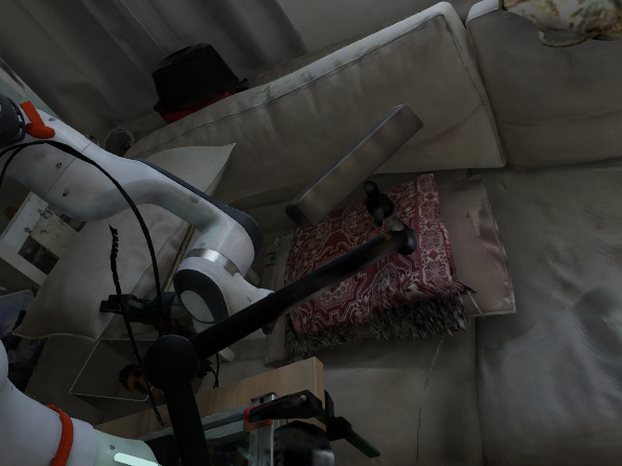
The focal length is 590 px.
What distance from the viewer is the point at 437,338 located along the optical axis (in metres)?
1.215

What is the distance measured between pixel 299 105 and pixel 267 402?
77.3cm

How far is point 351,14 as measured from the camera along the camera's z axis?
1484 millimetres

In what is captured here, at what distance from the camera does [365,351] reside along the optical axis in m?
1.279

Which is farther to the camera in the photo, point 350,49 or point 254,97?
point 254,97

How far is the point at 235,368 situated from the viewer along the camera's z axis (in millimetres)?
1394

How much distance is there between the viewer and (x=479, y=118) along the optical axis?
4.298ft

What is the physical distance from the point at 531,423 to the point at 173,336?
716 mm

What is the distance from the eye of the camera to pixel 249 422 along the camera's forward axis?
0.786 meters

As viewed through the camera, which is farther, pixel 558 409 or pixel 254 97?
pixel 254 97

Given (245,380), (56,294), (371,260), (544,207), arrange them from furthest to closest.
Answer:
(544,207), (56,294), (245,380), (371,260)

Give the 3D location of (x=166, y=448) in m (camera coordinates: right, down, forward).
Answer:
(-0.202, 0.302, 0.821)

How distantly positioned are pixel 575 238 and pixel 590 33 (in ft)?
1.338

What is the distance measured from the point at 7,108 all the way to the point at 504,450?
0.936 m

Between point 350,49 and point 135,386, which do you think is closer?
point 350,49

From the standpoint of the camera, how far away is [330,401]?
0.895m

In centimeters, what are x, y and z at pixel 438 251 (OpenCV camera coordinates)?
(24.6, 3.5, 113.8)

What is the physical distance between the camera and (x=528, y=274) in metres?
1.205

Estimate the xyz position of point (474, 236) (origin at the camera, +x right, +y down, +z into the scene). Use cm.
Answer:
(33.4, 0.7, 120.7)

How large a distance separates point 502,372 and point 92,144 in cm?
80.4

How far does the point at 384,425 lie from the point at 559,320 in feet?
1.240

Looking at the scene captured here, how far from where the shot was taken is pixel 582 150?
4.146 feet

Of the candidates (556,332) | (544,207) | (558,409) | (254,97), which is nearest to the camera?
(558,409)
